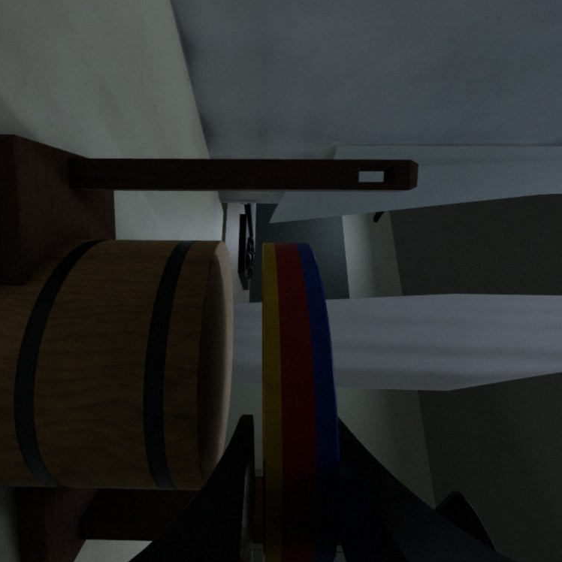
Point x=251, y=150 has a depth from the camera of 64.2 centimetres.
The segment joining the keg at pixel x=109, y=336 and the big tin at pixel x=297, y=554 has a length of 9.8 centimetres.
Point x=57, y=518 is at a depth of 17.7 centimetres.
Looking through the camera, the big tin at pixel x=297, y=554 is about 9.7 centimetres away.
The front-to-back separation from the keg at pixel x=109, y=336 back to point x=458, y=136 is 48.2 centimetres.
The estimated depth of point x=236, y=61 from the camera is 44.4 centimetres.
